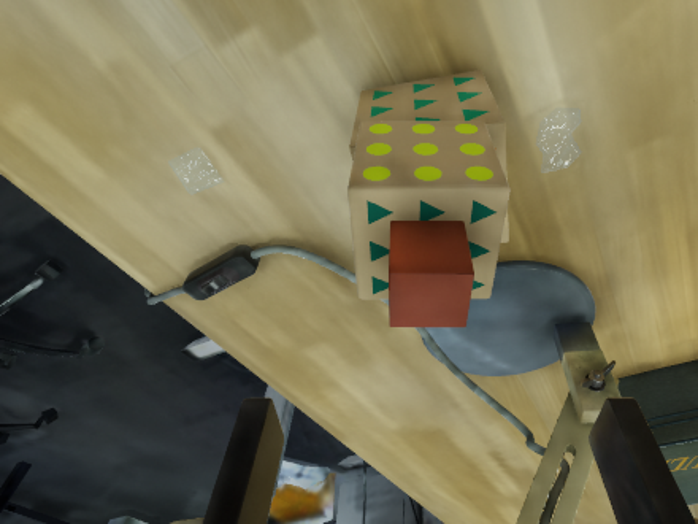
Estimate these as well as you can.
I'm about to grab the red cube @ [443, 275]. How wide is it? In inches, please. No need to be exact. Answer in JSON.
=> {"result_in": 1}
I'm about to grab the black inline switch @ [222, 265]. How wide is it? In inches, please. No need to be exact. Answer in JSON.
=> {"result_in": 1}
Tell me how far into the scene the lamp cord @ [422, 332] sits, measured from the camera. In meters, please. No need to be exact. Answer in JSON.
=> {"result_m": 0.33}
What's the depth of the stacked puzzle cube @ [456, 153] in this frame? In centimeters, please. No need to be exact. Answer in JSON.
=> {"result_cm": 15}
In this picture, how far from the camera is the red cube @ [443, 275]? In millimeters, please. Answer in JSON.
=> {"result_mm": 122}
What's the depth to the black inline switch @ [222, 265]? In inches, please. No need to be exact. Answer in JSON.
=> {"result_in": 12}
